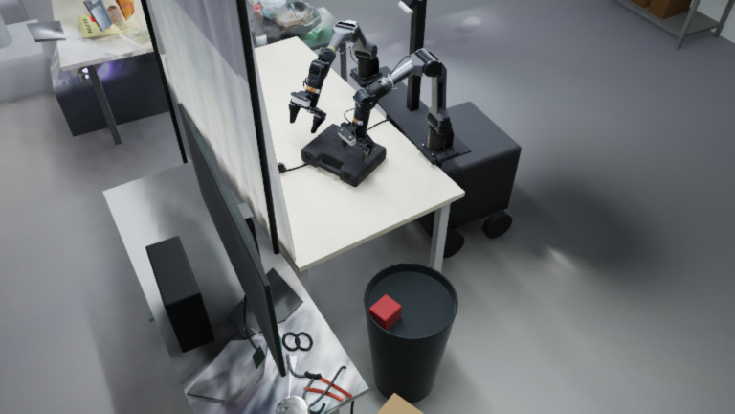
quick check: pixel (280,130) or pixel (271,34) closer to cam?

Pixel (280,130) is nearer.

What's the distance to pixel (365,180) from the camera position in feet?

Estimated at 7.6ft.

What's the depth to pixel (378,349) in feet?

Close to 7.3ft.

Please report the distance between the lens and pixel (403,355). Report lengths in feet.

Close to 7.0ft.

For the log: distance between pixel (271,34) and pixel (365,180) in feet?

Best guess: 4.6ft.

